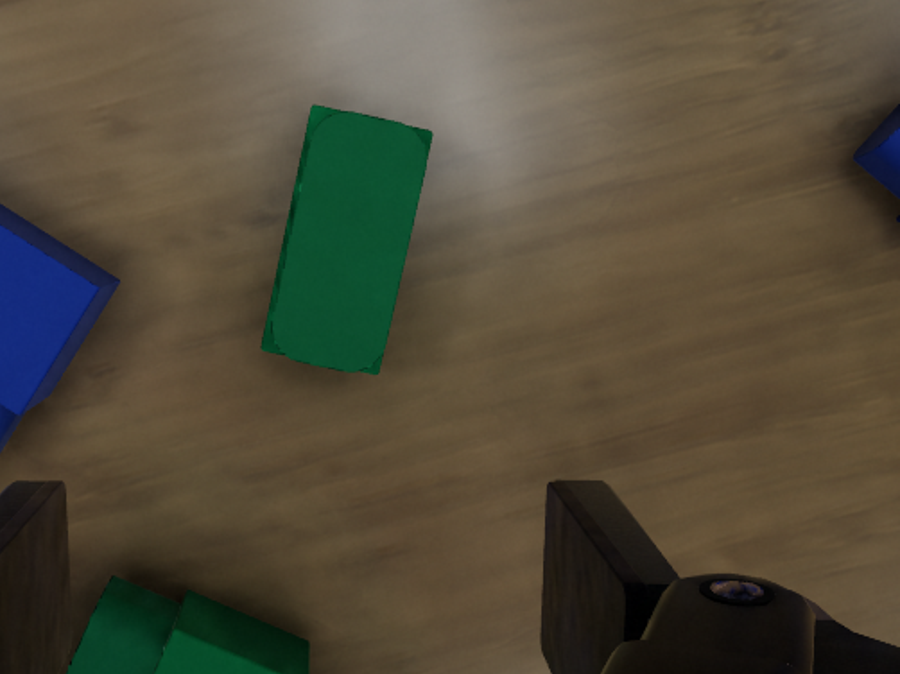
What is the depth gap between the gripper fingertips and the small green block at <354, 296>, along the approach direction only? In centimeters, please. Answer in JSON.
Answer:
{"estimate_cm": 12.6}
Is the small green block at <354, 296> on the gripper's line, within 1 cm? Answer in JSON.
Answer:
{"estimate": false}
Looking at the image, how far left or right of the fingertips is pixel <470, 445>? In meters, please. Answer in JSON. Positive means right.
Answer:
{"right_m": 0.043}
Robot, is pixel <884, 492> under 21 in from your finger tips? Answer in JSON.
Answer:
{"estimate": true}
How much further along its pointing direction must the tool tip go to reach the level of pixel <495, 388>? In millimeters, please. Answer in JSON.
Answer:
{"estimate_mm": 166}
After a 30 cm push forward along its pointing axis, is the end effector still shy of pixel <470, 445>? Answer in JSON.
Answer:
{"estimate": false}
